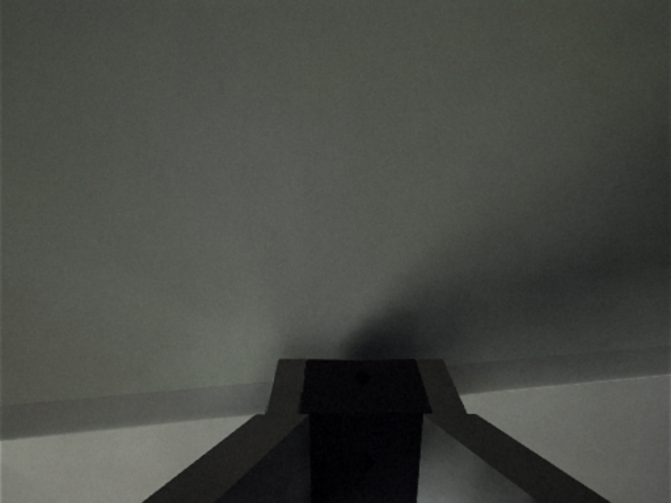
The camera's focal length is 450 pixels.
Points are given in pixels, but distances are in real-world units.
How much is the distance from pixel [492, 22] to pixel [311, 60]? 30 millimetres.
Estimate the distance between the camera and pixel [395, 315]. 85 millimetres.
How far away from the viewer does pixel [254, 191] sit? 75 millimetres.
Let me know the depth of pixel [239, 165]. 74 millimetres.
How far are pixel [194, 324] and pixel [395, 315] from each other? 37 millimetres.
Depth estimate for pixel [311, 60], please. 71 millimetres.
